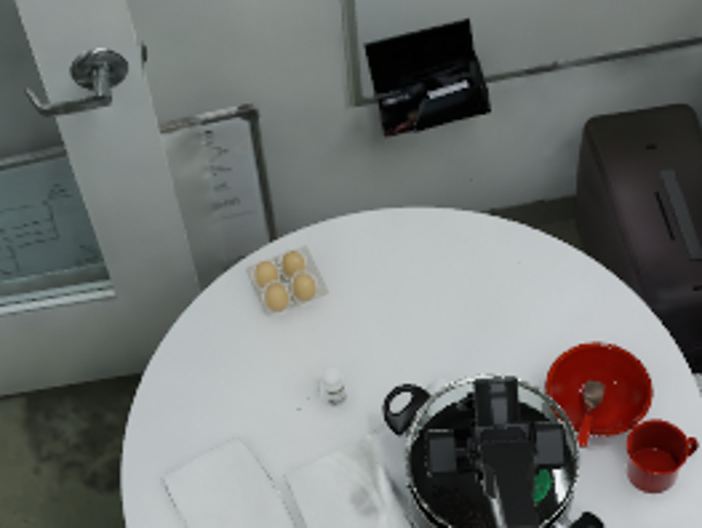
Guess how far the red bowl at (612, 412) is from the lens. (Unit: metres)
2.34 m or so.
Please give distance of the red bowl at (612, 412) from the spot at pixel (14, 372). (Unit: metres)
Just about 1.38 m.
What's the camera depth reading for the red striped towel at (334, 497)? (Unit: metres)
Approximately 2.28 m.
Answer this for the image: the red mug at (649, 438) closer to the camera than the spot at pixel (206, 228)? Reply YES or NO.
YES.
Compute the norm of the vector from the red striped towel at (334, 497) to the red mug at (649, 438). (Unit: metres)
It comes to 0.48 m.
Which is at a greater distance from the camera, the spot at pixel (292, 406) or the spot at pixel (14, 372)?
That would be the spot at pixel (14, 372).
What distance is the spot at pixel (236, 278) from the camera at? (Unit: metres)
2.51 m.
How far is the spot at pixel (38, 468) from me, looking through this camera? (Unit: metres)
About 3.13 m from the camera.
